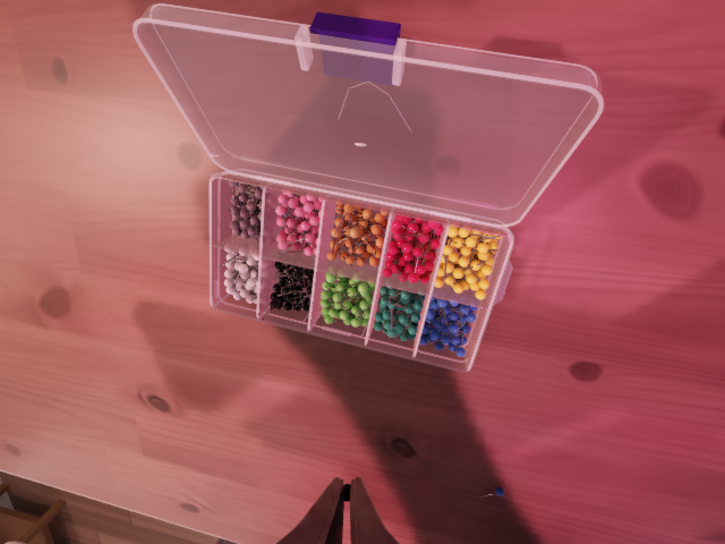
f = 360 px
How far does the clear compartment box at <279, 81> sit from point <135, 371> in cm? Reply in plain English.
Around 21 cm.
Measured from the camera, is the clear compartment box at <279, 81> farther than point <282, 18>? Reply YES or NO.
NO
For my depth test, please say which of point <8, 222> and point <625, 151> is the farther object. Reply in plain English.
It's point <8, 222>.
Point <135, 371>: less than 33 cm from camera? Reply YES or NO.
YES
Between point <8, 222> and point <625, 151>, how far is it in cm? Reply in plain English.
Around 30 cm.
How much distance separates the camera from point <632, 521> in cm? Reply in plain English.
Roughly 19 cm from the viewpoint.
How much more remote from the camera is point <11, 272> than point <67, 158> in cm? Reply in plain English.
4 cm.
